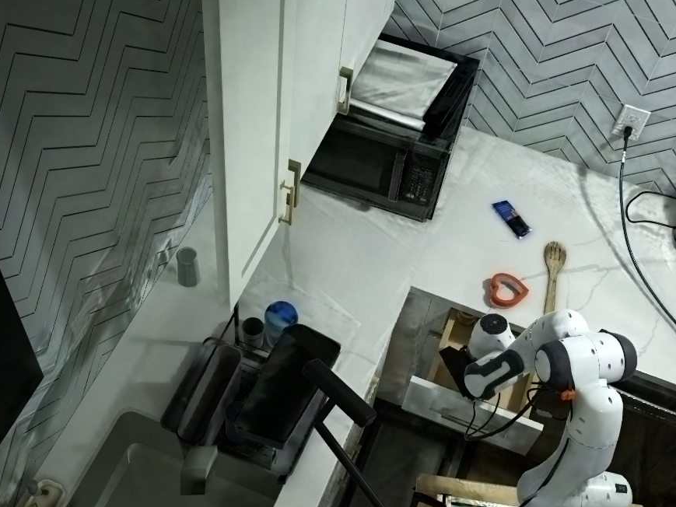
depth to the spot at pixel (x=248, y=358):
236 cm.
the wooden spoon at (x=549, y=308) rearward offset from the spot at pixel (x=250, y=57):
99 cm.
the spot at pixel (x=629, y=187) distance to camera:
283 cm.
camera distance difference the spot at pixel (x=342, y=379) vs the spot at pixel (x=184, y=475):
33 cm.
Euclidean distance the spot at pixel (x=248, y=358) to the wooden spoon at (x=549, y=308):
84 cm.
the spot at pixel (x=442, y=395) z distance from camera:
247 cm.
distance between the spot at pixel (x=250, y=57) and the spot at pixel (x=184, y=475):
98 cm.
